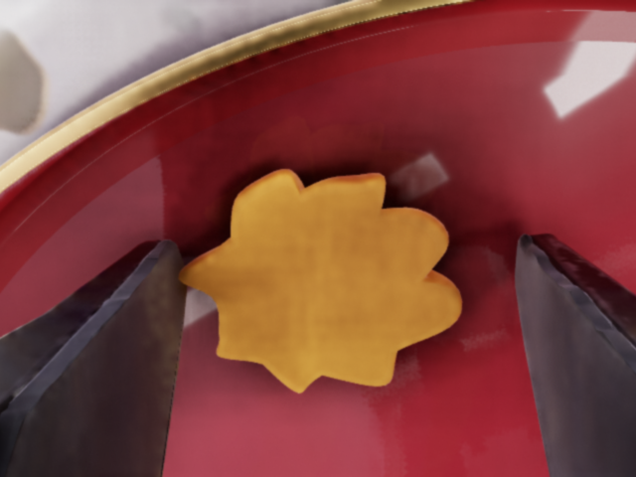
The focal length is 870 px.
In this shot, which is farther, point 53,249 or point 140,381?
point 53,249

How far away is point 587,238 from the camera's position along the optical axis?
0.156m

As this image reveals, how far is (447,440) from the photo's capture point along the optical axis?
0.587 feet

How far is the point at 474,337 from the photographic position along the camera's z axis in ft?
0.546

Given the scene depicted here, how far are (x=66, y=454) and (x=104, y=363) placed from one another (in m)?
0.016

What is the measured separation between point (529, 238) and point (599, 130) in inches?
0.88

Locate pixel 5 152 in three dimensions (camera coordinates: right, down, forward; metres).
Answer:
(-0.056, -0.015, 0.159)

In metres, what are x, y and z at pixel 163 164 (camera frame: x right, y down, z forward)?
(-0.027, -0.013, 0.152)

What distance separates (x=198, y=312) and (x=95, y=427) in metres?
0.062

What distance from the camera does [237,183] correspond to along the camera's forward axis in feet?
0.504

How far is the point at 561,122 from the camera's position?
5.73 inches

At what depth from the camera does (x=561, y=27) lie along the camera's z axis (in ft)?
0.453

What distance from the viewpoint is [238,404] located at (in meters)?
0.177

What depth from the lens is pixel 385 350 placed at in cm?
15.2

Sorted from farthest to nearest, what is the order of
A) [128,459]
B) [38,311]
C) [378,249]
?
[38,311] > [378,249] > [128,459]

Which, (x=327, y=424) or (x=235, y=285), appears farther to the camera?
(x=327, y=424)

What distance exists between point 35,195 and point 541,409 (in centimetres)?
9.4

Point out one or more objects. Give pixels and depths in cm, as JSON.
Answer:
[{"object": "golden flower cookie", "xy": [323, 267], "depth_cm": 14.5}]
